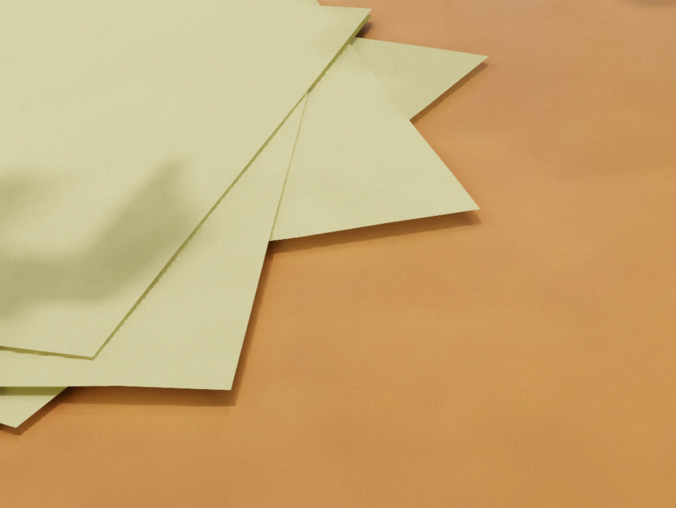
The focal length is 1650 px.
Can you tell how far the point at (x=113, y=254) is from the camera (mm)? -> The depth of the point at (x=113, y=254) is 475mm.
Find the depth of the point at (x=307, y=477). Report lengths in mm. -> The camera is separated from the point at (x=307, y=477) by 384mm.
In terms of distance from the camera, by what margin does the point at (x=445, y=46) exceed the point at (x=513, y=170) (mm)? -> The depth of the point at (x=445, y=46) exceeds that of the point at (x=513, y=170) by 105mm.
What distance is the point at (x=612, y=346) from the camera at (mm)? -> The distance from the camera to the point at (x=612, y=346) is 432mm.
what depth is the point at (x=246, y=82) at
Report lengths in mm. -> From where the picture was taken, the point at (x=246, y=82) is about 594mm away.
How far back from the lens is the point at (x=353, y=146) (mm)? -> From the viewpoint of this photo, the point at (x=353, y=146) is 544mm away.
